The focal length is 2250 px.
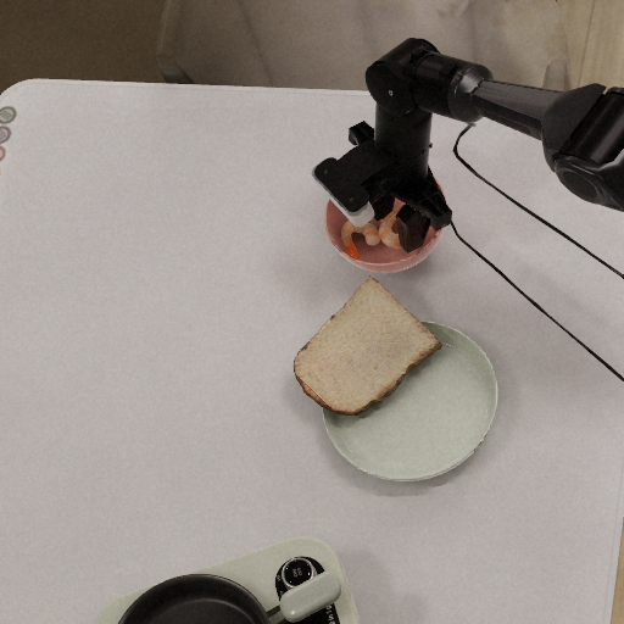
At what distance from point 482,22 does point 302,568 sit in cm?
75.1

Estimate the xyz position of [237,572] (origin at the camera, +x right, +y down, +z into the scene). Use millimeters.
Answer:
(-73, 254, 2194)

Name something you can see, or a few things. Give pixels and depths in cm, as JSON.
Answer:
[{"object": "shrimp", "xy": [386, 237], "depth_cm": 237.7}]

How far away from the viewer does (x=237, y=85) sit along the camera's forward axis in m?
2.645

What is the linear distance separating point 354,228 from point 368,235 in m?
0.018

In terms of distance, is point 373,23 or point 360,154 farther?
point 373,23

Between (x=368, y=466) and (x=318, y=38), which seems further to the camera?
(x=318, y=38)

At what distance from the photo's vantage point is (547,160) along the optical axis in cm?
205.7

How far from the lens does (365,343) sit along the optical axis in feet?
7.594

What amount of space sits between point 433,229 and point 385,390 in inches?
7.81

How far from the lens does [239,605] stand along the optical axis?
7.165 feet

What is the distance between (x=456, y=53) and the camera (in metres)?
2.652

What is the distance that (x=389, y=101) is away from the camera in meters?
2.197

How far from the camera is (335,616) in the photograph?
2150mm

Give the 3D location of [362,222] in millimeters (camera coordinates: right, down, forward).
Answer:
(51, -90, 2255)

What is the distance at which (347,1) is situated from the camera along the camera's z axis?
264.3 cm

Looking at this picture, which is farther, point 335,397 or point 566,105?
point 335,397

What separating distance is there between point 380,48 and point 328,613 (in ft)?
2.649
